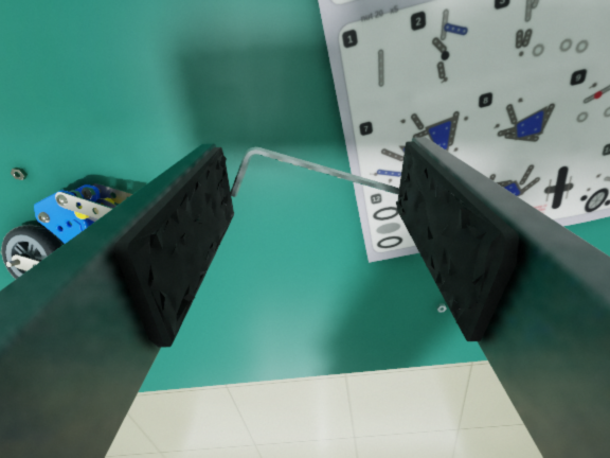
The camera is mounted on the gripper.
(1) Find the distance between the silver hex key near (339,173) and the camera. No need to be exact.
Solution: ~3 in
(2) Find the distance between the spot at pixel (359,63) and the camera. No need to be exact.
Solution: ~5 in
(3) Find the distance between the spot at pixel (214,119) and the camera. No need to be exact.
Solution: ~5 in
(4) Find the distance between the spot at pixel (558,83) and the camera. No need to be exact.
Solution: ~5 in
